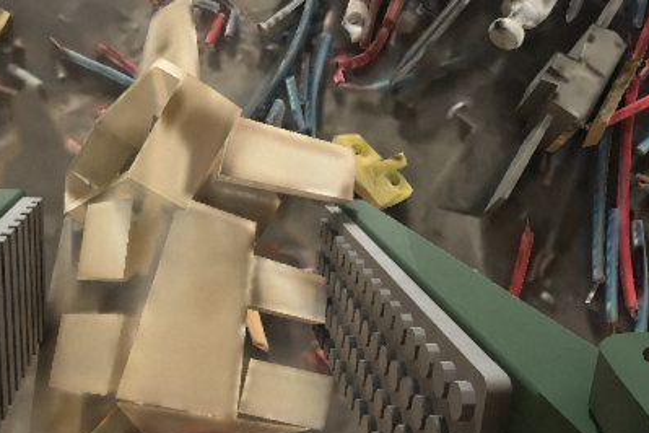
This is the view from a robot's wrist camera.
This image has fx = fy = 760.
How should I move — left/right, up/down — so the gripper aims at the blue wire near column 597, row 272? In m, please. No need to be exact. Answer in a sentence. Correction is 0.14 m right and 0.04 m down.
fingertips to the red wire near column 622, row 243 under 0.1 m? no
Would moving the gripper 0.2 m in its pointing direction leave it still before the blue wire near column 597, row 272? no
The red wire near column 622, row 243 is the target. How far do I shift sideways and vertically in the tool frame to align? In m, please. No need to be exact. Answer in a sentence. The gripper should go 0.15 m right and 0.03 m down.
